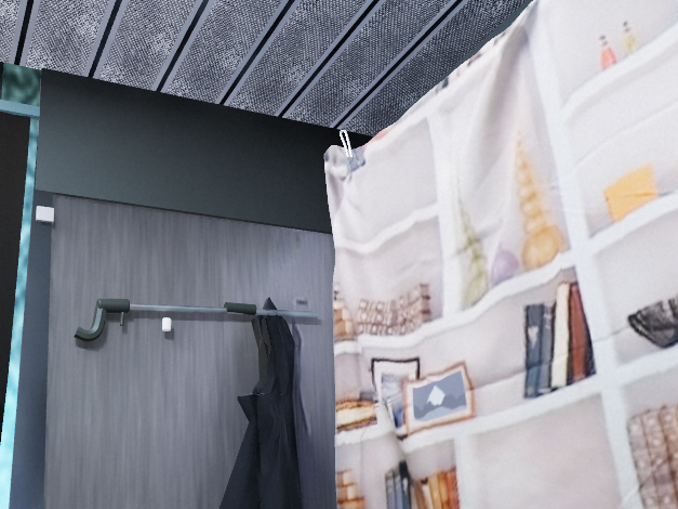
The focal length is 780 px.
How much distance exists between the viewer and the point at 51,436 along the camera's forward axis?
1.898m

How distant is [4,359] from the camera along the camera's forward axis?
1.905m

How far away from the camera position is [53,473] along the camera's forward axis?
1870 mm

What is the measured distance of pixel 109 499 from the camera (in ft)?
6.278

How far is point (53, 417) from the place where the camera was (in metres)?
1.917

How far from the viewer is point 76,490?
188.2 cm

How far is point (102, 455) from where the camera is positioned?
1943 mm

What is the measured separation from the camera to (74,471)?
1.895 m
